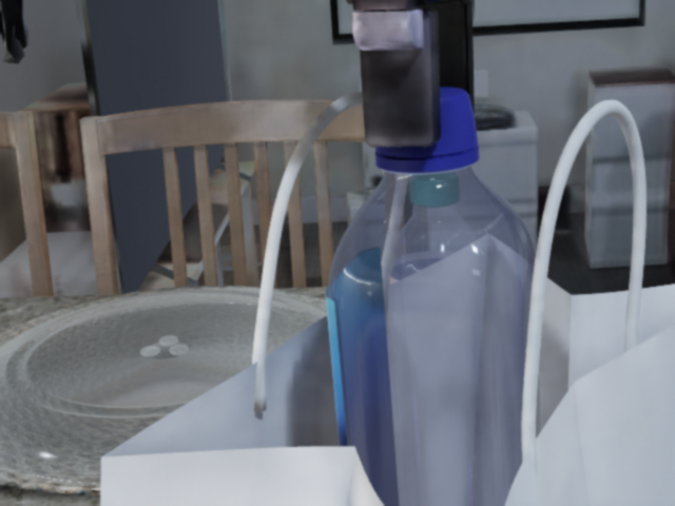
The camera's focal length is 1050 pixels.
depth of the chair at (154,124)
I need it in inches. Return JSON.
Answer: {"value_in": 60.2}
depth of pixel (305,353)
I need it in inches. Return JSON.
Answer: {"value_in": 14.6}
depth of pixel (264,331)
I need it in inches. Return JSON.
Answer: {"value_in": 13.3}
